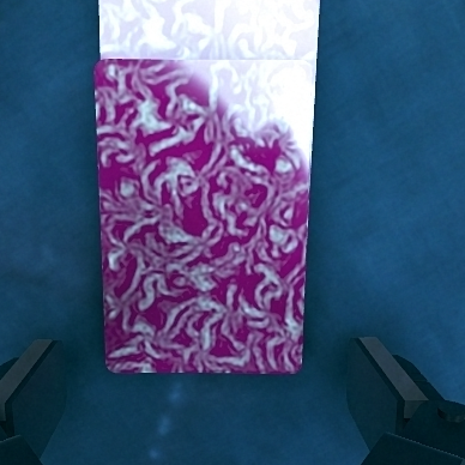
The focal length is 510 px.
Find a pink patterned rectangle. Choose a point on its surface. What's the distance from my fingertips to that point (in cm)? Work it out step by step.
Where the fingertips would meet: pixel (206, 363), depth: about 14.9 cm
Pink patterned rectangle: pixel (233, 305), depth: about 14.5 cm
Forward = object depth - fingertip depth = 14.5 - 14.9 = -0.4 cm
Right of the fingertips: about 0.8 cm
Down from the fingertips: about -1.8 cm
Straight-line distance = sqrt(forward^2 + right^2 + down^2) = sqrt((-0.4)^2 + 0.8^2 + (-1.8)^2) = 2.0 cm
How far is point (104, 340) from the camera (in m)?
0.151
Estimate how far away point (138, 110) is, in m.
0.135
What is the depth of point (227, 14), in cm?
13.3
